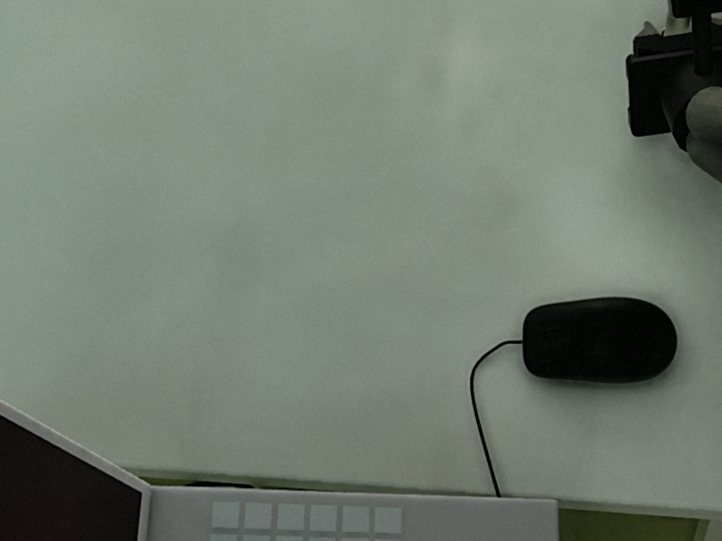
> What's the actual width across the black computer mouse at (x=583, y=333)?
6.2 cm.
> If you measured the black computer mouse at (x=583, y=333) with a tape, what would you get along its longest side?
11.1 cm.
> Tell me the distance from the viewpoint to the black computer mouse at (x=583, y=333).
96.8 cm.
